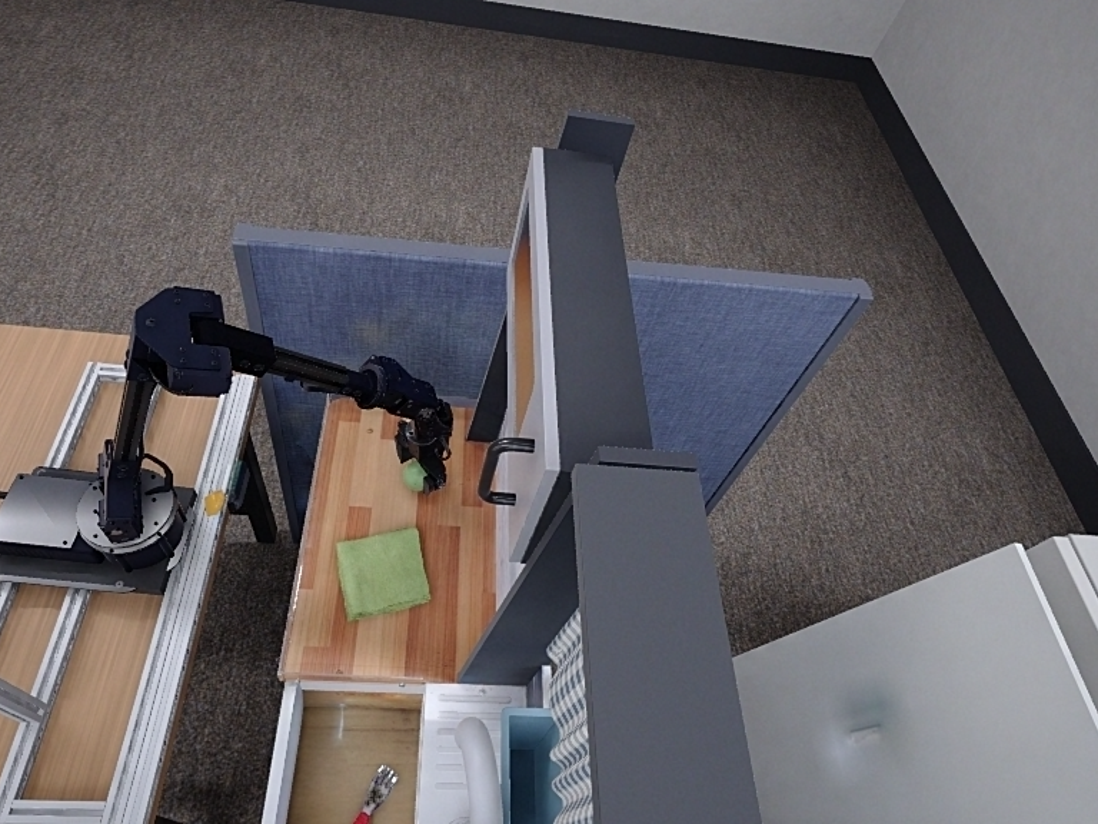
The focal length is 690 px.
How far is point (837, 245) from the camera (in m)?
2.24
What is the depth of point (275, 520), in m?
1.46
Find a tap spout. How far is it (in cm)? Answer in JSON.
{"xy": [486, 788], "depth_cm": 55.9}
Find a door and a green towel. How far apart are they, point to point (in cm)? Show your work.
Door: at (532, 428), depth: about 48.2 cm
Green towel: at (396, 575), depth: about 87.1 cm
Gap across the image: about 24.6 cm
Depth gap = 87.1 - 48.2 = 38.9 cm
Straight-line distance = sqrt(gap across the image^2 + depth gap^2) = sqrt(24.6^2 + 38.9^2) = 46.0 cm
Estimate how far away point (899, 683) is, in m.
0.95
